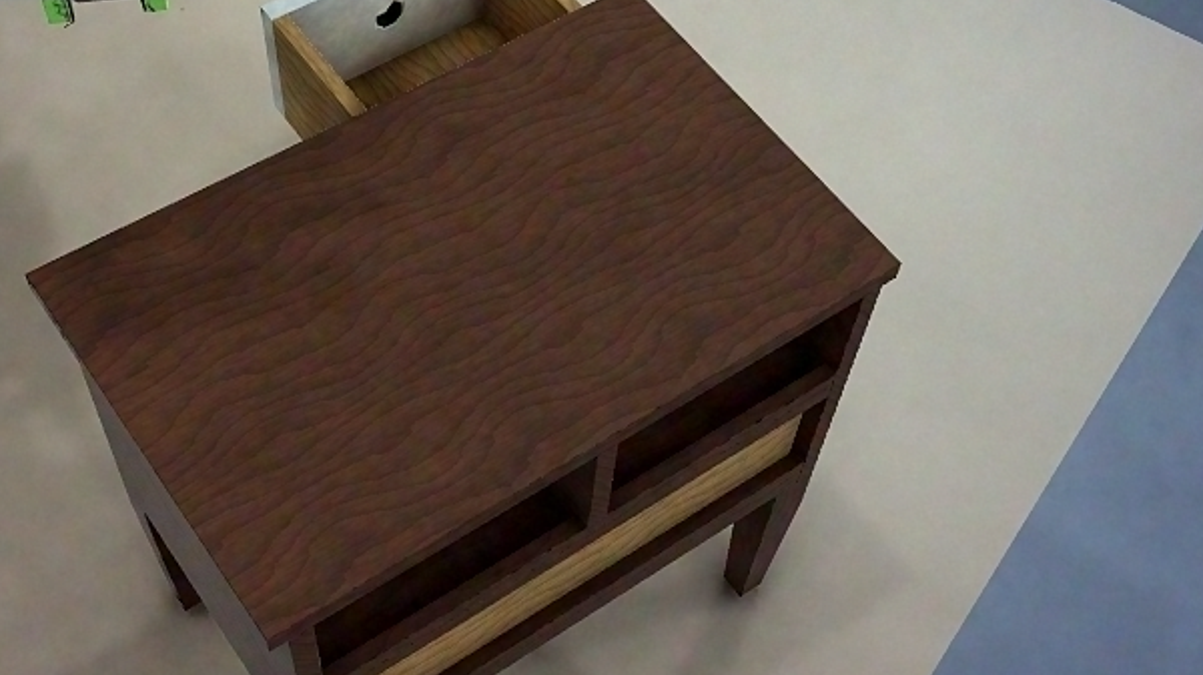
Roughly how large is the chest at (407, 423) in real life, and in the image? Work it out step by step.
Actual size ≈ 26.5 cm
Edge pixels: (166, 577), (807, 168)
Size in the image = √((807 − 166)² + (577 − 168)²) = 760 px
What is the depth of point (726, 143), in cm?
54.7
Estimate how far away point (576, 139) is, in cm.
54.4
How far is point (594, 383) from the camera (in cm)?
49.5
